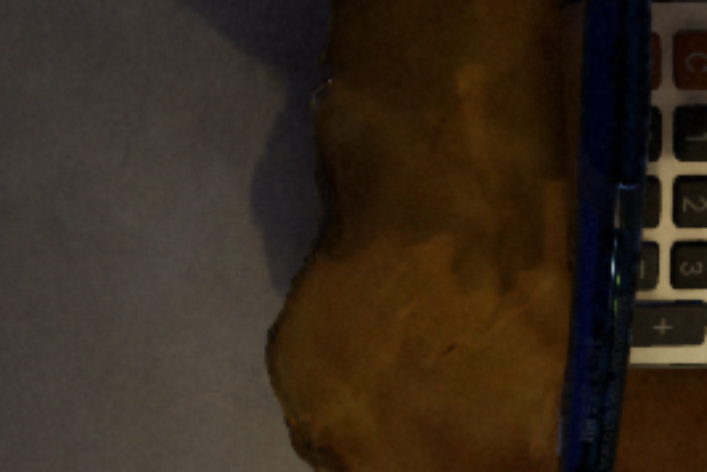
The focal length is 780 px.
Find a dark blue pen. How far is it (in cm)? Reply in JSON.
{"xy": [612, 38], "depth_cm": 10.2}
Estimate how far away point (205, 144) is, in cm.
20.6
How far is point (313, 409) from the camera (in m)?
0.20
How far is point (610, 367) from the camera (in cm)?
13.3
